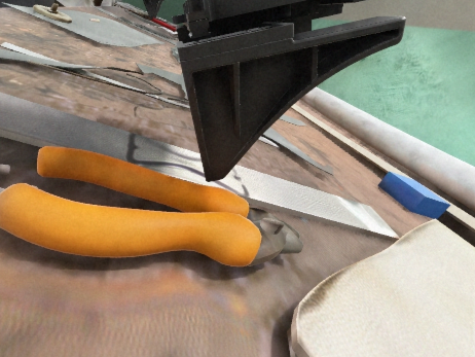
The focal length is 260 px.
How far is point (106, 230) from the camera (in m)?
0.101
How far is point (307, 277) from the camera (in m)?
0.152
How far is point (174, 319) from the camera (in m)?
0.101
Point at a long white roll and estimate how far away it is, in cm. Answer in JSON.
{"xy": [429, 159], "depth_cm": 53.9}
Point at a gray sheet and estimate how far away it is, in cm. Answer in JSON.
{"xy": [104, 31], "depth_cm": 58.8}
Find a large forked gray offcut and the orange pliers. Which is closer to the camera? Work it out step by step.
Large forked gray offcut: pixel (293, 149), depth ≈ 34.6 cm
Orange pliers: pixel (96, 230), depth ≈ 10.0 cm
Compare the depths: 10.0 < 34.6
Closer: orange pliers
